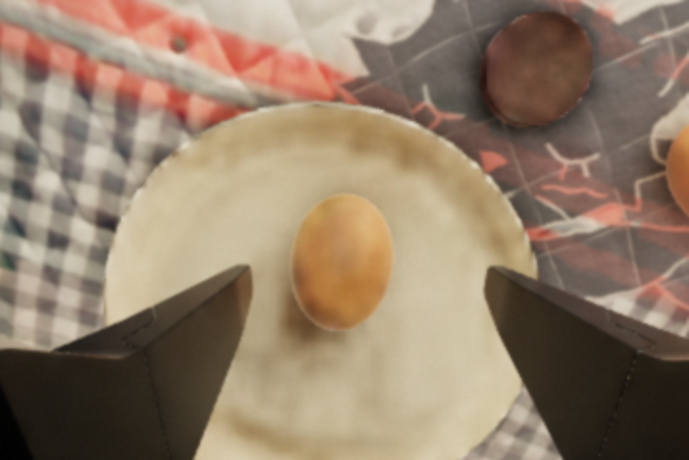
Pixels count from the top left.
The width across the dark brown round cookie at (528, 83) works out to 47 millimeters.
